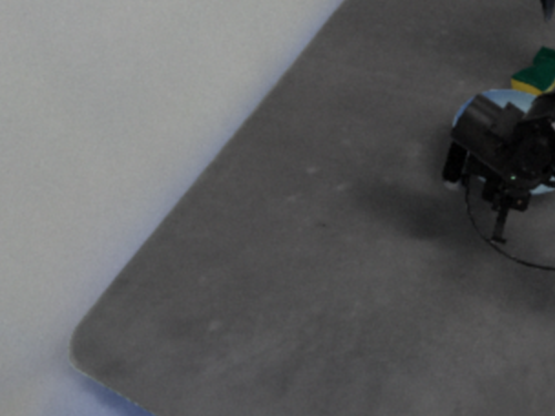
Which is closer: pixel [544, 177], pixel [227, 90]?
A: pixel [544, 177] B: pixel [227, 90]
A

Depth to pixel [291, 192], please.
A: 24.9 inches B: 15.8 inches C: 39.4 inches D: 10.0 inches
C

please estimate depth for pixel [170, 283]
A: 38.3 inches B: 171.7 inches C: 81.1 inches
A

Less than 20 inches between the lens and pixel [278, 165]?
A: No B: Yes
A

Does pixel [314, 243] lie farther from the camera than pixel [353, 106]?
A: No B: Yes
A

